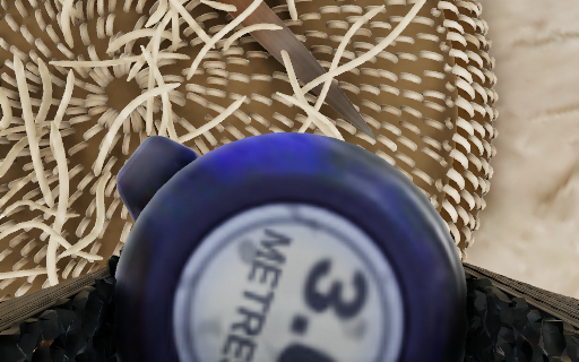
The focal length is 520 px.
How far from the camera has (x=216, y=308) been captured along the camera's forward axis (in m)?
0.076

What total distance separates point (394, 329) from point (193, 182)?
37 mm

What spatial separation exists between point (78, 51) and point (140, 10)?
24 millimetres

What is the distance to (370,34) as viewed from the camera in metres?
0.171

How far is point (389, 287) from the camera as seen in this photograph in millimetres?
76

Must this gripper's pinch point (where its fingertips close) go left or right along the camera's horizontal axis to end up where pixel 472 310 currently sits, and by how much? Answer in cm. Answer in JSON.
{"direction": "right", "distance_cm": 2.8}

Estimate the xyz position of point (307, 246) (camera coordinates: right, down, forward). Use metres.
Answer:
(0.003, 0.010, 0.077)

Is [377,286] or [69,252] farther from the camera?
[69,252]

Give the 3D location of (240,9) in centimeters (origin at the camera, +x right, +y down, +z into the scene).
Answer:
(-1.5, -5.2, 15.8)

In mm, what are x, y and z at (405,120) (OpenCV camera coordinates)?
(38, -20, 171)

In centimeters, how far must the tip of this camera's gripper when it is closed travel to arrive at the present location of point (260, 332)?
3.1

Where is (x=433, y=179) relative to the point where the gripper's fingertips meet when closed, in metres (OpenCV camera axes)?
(0.047, -0.022, 0.064)

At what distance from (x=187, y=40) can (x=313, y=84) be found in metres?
0.045

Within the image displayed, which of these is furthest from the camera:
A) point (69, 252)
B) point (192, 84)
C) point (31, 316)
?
point (192, 84)

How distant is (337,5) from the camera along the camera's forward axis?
0.171 m

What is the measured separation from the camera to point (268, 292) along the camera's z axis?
0.076m

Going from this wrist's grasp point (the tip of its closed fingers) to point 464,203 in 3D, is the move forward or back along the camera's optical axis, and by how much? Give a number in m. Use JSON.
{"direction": "forward", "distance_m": 0.065}

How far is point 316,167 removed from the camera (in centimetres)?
7.9

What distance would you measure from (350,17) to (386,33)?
0.013m

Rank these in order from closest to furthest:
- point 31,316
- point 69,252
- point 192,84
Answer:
point 31,316, point 69,252, point 192,84

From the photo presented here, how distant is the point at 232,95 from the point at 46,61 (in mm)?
61

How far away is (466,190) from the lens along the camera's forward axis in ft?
0.562

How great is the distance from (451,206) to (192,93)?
0.090 meters

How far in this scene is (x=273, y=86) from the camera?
16.8 cm

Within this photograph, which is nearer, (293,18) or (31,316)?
(31,316)

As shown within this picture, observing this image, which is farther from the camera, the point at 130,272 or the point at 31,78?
the point at 31,78

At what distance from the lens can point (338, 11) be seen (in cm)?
17.0
